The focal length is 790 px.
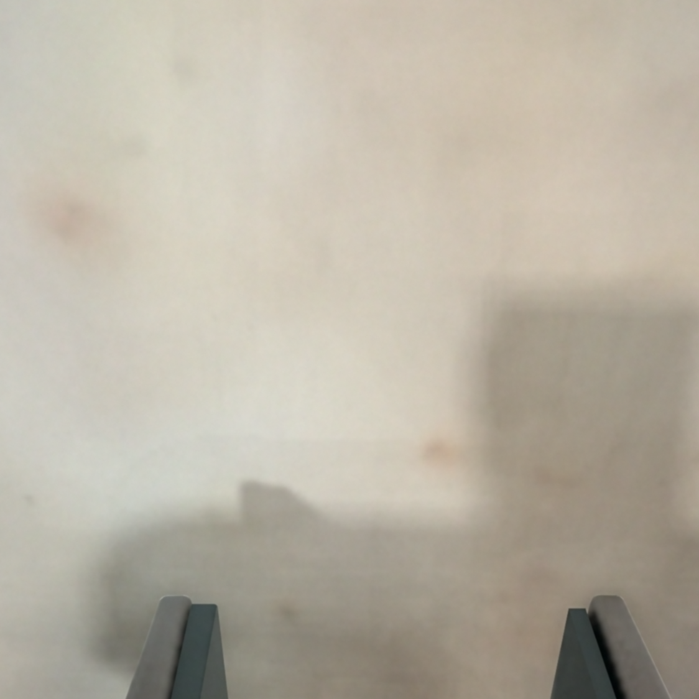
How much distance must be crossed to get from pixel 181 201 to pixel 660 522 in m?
0.08

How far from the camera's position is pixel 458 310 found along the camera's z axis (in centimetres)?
10.4

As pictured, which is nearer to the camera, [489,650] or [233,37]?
[233,37]

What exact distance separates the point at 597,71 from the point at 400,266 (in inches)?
1.26

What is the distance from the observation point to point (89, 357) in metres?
0.11

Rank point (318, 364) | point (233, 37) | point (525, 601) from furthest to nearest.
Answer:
point (525, 601) > point (318, 364) > point (233, 37)

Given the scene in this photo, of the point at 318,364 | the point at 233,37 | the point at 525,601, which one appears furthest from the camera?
the point at 525,601

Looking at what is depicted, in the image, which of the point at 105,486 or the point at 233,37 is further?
the point at 105,486

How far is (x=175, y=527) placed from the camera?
0.13 metres

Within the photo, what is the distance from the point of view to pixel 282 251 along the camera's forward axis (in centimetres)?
10.1

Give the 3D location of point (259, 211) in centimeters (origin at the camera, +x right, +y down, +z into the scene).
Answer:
(-1.1, -1.7, 9.8)

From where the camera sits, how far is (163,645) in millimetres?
87

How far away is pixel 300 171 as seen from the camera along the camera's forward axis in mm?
96

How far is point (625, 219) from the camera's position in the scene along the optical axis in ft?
0.32

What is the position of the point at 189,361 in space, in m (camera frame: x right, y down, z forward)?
(-0.022, 0.002, 0.110)

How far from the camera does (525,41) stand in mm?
87

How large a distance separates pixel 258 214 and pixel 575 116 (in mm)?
39

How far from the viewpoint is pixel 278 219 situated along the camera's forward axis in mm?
99

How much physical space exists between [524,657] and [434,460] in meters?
0.05

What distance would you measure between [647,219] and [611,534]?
0.05 metres

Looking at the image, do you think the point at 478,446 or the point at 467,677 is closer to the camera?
the point at 478,446

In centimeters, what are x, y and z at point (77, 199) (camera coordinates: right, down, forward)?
(-3.4, -1.9, 9.9)

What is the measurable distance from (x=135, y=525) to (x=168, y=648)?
4.2cm
